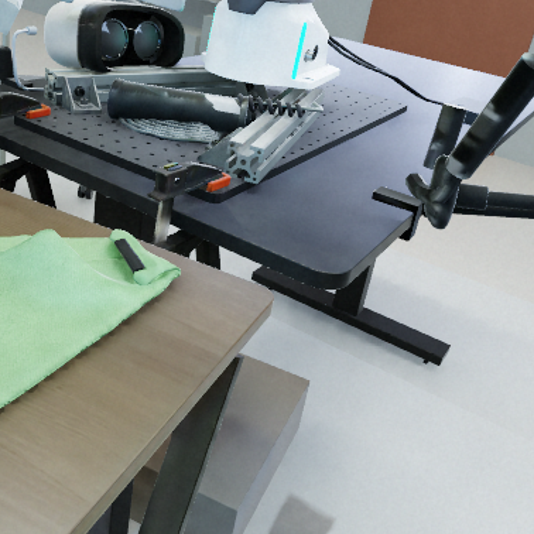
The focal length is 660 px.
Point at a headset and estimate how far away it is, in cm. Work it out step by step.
Pixel: (75, 37)
Endpoints: (83, 67), (103, 0)
Size in pixels = sqrt((103 - 83)^2 + (67 - 0)^2) = 70 px
True size ≈ 9.1 cm
Depth = focal length * true size / size in pixels = 660 * 9.1 / 70 = 85.8 cm
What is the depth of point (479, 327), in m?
2.002
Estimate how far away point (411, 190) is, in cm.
66.6
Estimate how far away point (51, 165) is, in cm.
72.6
